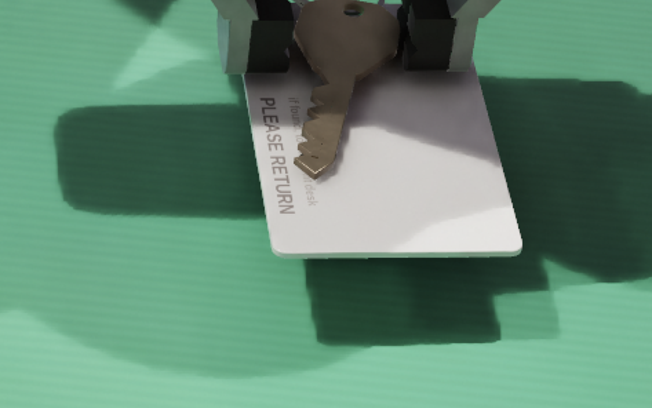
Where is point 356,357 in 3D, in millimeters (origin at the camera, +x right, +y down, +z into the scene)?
(7, 33, 593)

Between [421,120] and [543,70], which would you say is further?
[543,70]

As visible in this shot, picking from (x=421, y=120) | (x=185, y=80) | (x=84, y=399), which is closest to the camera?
(x=84, y=399)

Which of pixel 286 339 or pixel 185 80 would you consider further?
pixel 185 80

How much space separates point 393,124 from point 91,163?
0.072 m

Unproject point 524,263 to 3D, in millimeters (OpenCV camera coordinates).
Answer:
(45, 13, 620)

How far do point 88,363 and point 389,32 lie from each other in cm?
10.7

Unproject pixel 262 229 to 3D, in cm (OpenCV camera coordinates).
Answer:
(-1.4, 0.6, 62.1)

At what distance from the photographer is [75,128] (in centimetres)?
64.2

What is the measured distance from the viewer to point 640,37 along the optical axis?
0.686 meters

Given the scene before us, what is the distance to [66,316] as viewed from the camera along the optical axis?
595mm

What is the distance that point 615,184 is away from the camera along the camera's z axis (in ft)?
2.111

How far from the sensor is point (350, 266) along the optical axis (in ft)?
2.016

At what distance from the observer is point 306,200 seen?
1.938ft

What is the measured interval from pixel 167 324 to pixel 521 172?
0.099 metres

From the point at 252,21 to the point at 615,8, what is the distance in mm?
124

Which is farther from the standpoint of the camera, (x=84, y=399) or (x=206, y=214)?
(x=206, y=214)

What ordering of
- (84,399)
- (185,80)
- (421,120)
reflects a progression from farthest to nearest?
1. (185,80)
2. (421,120)
3. (84,399)

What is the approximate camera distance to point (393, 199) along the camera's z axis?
594 mm

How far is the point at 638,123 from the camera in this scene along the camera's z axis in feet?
2.168

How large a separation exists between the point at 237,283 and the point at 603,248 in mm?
85

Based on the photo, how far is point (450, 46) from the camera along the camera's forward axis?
2.037 feet
